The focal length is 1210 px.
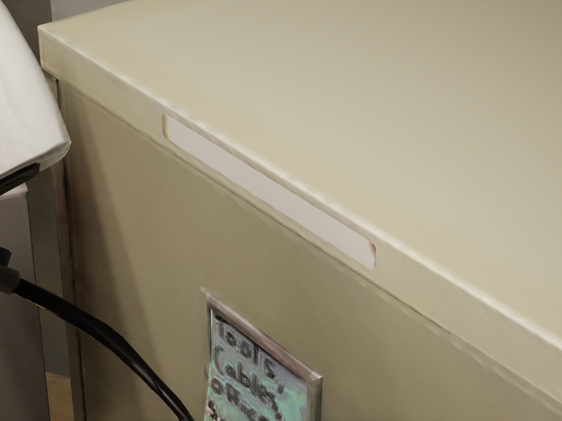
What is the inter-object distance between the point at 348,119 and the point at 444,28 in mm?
125

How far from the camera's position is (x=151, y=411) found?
2.305 ft

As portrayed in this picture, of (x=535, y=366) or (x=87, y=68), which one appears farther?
(x=87, y=68)

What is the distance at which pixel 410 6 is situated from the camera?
688 millimetres

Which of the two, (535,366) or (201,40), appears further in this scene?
(201,40)

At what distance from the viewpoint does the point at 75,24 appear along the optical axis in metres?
0.655

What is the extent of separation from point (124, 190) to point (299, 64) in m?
0.113

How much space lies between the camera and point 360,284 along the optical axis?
1.655 feet

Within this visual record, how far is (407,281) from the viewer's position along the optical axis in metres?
0.479

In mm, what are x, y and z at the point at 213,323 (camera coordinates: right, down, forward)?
(-34, 57, 608)

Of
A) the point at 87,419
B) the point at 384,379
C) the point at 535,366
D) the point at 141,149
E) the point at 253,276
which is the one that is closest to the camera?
the point at 535,366

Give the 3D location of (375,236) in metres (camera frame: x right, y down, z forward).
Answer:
(0.038, 0.010, 0.486)

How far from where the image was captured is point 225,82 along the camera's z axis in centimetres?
59.8

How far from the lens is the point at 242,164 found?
54.3cm

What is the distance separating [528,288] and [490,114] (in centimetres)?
14.2

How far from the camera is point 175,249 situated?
2.023 feet

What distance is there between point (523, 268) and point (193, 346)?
22.5cm

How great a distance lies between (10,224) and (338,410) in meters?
0.352

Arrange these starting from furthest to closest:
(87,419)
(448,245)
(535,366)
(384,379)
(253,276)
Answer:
(87,419) → (253,276) → (384,379) → (448,245) → (535,366)

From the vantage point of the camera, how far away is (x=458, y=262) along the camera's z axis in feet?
1.537

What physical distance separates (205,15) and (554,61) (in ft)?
0.624

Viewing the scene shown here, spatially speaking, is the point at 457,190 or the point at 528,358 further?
the point at 457,190

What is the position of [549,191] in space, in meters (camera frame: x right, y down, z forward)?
(0.114, -0.008, 0.516)
